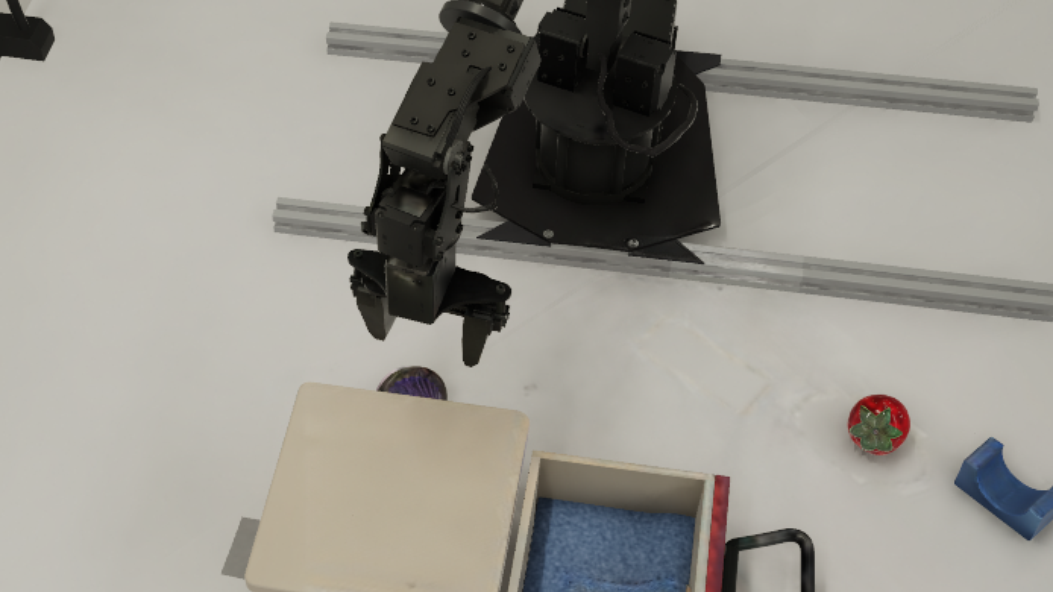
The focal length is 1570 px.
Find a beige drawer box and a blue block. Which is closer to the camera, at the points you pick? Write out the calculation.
Beige drawer box: at (399, 569), depth ~ 91.5 cm
Blue block: at (1024, 518), depth ~ 101.6 cm
Compare the depths: 91.5 < 101.6
Closer to the camera: beige drawer box
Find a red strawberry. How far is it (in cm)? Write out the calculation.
Location: (883, 416)
Edges: (857, 402), (901, 446)
Apparent size = sqrt((901 - 857)**2 + (446 - 402)**2) = 62 px
True size ~ 4.1 cm
Depth = focal length * true size / apparent size = 1570 * 4.1 / 62 = 103.8 cm
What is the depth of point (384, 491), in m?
0.950
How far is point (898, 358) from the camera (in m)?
1.123
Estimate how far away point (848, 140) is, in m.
1.260
